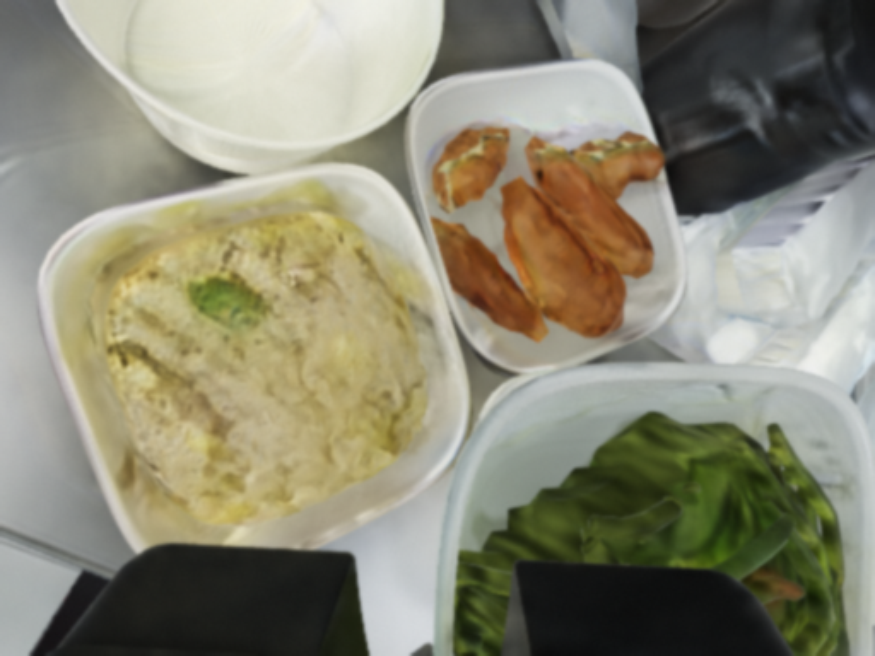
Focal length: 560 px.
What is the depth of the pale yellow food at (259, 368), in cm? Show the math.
True size ≈ 11.8 cm
Edges: (124, 414), (410, 319)
Apparent size = √((410 - 124)² + (414 - 319)²) = 301 px
Depth = focal length × true size / apparent size = 560 × 11.8 / 301 = 22.0 cm
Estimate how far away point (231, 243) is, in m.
0.227
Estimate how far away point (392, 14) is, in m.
0.256
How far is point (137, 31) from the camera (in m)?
0.256
